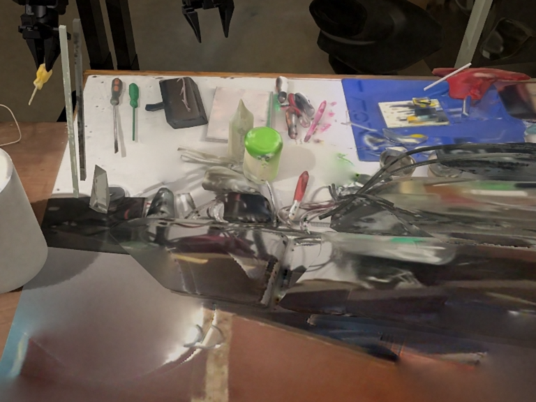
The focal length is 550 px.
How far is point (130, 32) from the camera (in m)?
1.826
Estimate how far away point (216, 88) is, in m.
1.368
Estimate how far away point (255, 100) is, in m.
1.351
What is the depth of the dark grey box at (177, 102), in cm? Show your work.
True size: about 13.6 cm
Edge pixels: (145, 107), (201, 100)
Size in the image = sqrt((201 - 145)^2 + (107 - 100)^2) = 56 px
Distance = focal length * true size / size in the image = 550 * 13.6 / 56 = 133.6 cm
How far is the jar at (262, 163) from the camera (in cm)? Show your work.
True size: about 12.0 cm
Edge pixels: (261, 184), (264, 127)
Size in the image = sqrt((264 - 261)^2 + (184 - 127)^2) = 57 px
Distance = focal length * true size / size in the image = 550 * 12.0 / 57 = 115.8 cm
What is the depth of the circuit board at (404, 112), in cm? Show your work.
True size: about 15.3 cm
Edge pixels: (382, 114), (443, 110)
Size in the image = sqrt((443 - 382)^2 + (114 - 110)^2) = 61 px
Distance = focal length * true size / size in the image = 550 * 15.3 / 61 = 138.0 cm
